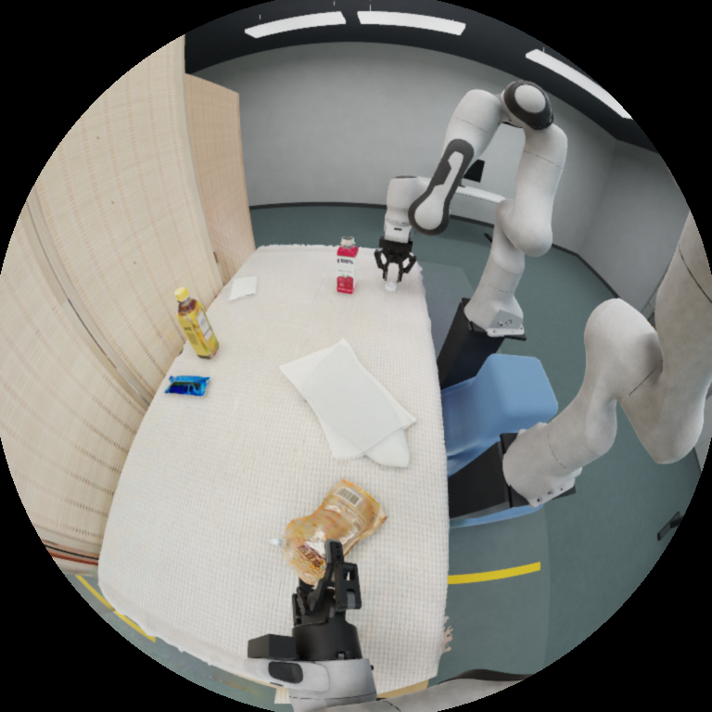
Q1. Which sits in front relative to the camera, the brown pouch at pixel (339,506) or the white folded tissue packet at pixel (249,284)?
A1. The brown pouch is nearer.

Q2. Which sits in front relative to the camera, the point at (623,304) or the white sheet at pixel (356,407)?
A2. The point at (623,304) is nearer.

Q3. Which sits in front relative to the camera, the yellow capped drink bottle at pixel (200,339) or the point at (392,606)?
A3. The point at (392,606) is nearer.

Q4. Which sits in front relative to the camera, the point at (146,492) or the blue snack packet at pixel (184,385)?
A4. The point at (146,492) is nearer.

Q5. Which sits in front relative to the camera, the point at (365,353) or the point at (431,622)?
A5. The point at (431,622) is nearer.

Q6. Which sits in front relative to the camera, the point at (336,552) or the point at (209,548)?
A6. The point at (336,552) is nearer.

